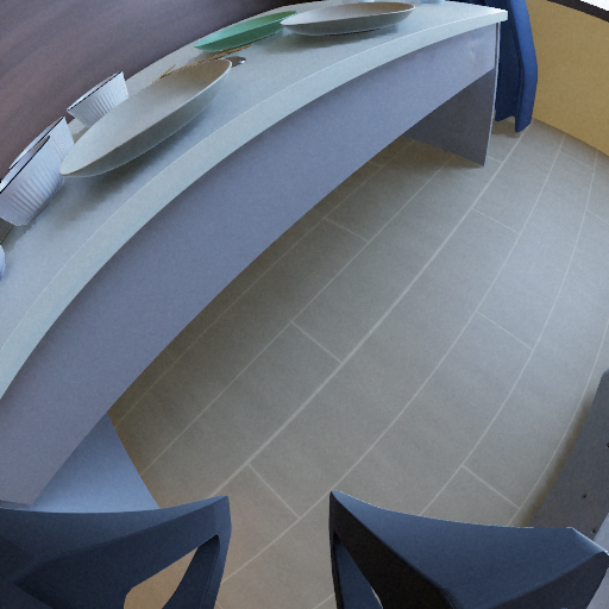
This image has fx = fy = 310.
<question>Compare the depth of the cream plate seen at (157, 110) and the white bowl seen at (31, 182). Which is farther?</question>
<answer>the cream plate</answer>
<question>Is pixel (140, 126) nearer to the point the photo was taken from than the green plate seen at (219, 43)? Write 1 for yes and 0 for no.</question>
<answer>1</answer>
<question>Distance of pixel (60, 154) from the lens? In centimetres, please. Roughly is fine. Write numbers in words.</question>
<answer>thirty centimetres</answer>
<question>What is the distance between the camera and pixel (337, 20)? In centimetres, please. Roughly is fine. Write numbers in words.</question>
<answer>twenty-five centimetres</answer>
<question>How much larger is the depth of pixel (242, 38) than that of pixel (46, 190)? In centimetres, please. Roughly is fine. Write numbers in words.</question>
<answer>eleven centimetres</answer>
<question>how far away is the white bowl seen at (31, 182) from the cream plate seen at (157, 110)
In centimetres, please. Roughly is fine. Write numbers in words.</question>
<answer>sixteen centimetres</answer>
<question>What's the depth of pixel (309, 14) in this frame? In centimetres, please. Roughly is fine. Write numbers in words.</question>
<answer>thirty-five centimetres</answer>
